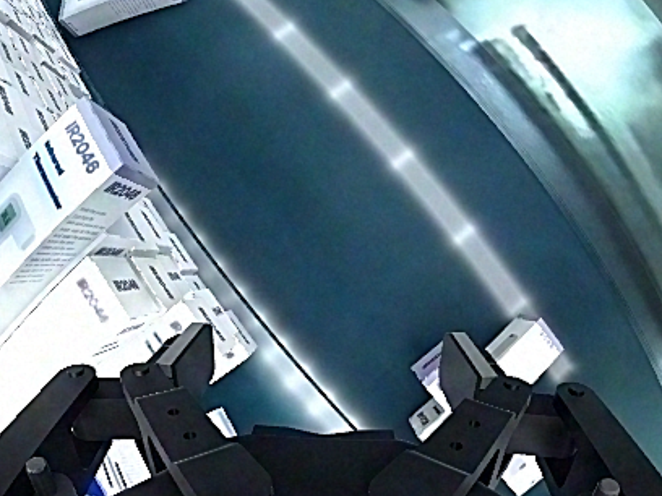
the white box at (64, 180) sideways distance from gripper:
Left 5.0 inches
the spot at pixel (408, 308) sideways distance from gripper:
Right 3.1 inches
the spot at pixel (119, 349) sideways distance from gripper:
Left 5.9 inches
the spot at pixel (432, 172) sideways distance from gripper:
Right 4.2 inches
the spot at pixel (119, 349) forward separation from the gripper tips along the tool axis:
3.6 inches
required vertical TCP shift to the white box at (64, 180), wrist frame:
Up 2.6 inches
remaining stroke from fingertips to the white box at (64, 180):
1.0 inches
